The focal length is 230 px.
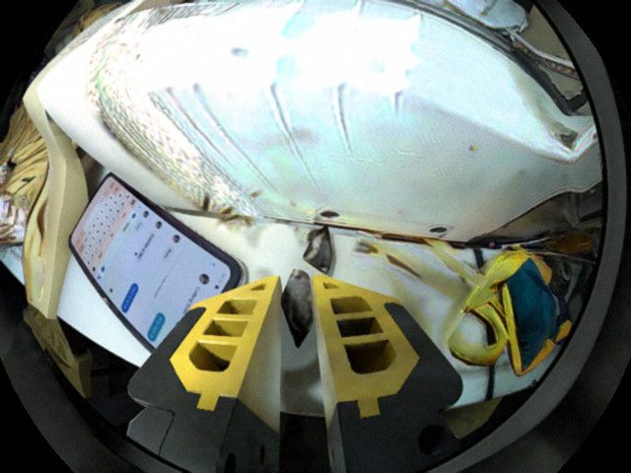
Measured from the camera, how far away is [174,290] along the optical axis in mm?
114

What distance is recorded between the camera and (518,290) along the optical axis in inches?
4.45

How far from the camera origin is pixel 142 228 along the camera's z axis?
12.5 cm

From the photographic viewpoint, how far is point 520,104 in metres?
0.053

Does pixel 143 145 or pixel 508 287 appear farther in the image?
pixel 508 287

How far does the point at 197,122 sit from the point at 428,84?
7.0cm

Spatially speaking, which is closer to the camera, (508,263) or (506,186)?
(506,186)

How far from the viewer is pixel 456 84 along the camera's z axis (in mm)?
49

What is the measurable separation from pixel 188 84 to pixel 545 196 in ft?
0.457

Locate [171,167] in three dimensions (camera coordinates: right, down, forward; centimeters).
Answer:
(-6.2, -3.0, 8.4)

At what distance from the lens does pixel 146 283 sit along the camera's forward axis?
114 mm

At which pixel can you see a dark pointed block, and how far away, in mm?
(300, 294), 93 mm

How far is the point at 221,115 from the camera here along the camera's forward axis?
6.1 cm

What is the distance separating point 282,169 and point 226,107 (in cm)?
3.2

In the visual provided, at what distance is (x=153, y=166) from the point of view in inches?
3.26

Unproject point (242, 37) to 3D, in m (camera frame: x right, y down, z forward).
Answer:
(-0.021, -0.057, 0.047)

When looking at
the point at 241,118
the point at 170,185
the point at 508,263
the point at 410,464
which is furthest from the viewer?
the point at 508,263

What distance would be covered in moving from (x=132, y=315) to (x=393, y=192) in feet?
0.522
